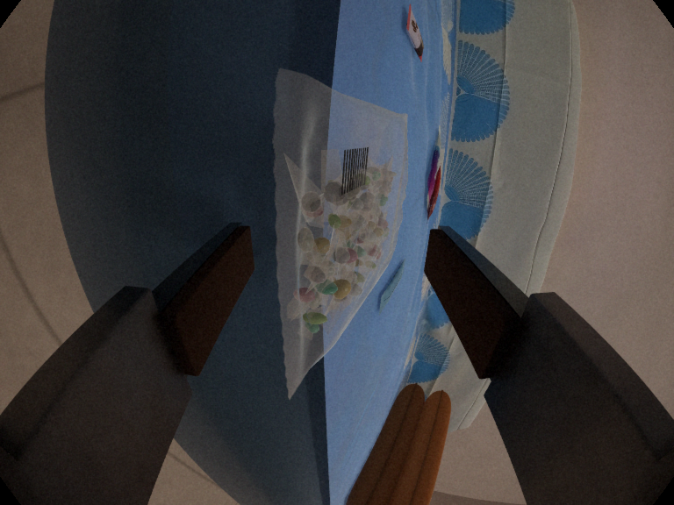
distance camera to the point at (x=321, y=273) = 3.3 inches
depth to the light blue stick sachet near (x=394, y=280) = 10.8 inches
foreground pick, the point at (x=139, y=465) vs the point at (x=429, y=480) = the point at (x=139, y=465)
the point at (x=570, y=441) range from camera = 0.8 inches
